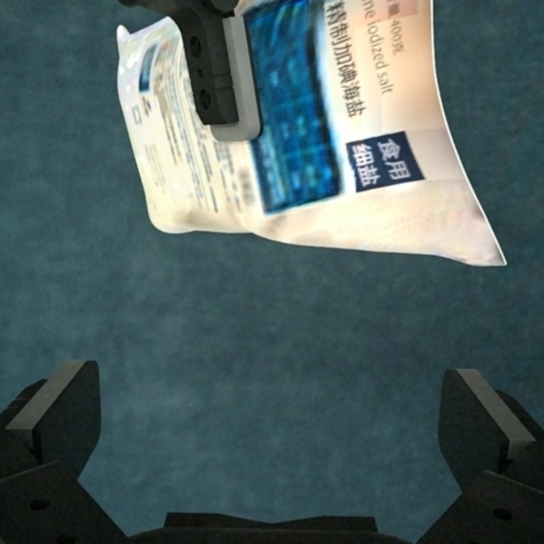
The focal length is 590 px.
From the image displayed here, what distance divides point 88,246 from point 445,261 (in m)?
0.225

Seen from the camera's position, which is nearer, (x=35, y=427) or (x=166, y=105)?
(x=35, y=427)

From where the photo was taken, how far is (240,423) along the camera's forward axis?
15.04 inches

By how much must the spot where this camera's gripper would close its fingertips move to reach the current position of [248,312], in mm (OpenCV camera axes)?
(-15, -5, 223)

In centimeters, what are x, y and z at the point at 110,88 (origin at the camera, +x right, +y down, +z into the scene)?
(-10.1, -11.4, 36.9)

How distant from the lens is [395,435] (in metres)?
0.382

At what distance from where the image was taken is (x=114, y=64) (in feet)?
1.206

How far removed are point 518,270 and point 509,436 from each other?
0.940 ft

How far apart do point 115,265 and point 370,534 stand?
0.316 meters

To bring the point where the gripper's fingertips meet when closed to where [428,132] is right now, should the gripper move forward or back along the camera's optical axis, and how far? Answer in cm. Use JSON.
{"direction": "forward", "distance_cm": 1.9}

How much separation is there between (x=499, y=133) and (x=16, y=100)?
301 mm

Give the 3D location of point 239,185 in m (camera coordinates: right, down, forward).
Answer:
(-0.012, -0.031, 0.212)

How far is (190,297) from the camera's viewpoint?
0.377 m

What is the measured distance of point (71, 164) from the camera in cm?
37.2

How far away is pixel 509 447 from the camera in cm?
11.0

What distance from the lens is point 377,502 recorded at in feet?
1.262

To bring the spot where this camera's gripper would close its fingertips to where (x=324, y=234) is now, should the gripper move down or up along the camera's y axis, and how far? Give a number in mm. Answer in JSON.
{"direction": "up", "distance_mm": 43}

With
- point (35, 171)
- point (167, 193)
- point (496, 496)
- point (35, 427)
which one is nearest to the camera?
point (496, 496)

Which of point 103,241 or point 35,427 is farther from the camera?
point 103,241

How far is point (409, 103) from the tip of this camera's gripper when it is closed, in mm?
91

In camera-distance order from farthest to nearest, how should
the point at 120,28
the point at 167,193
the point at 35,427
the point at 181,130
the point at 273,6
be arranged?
the point at 120,28 → the point at 167,193 → the point at 181,130 → the point at 273,6 → the point at 35,427

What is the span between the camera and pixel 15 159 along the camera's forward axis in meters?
0.372

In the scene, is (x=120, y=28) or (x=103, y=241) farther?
(x=103, y=241)

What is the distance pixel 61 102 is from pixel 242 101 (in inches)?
8.82

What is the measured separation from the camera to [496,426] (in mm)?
115

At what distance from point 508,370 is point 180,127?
10.46 inches

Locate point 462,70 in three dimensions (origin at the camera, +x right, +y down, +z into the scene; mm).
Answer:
(117, -124, 366)
